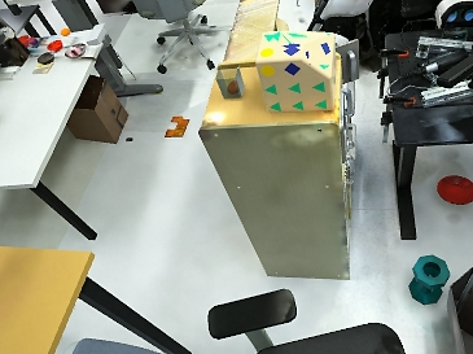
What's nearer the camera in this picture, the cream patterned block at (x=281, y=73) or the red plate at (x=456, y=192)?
The cream patterned block.
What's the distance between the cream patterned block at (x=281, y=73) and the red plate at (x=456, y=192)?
About 1.35 m.
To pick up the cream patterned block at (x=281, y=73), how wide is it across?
About 0.19 m.
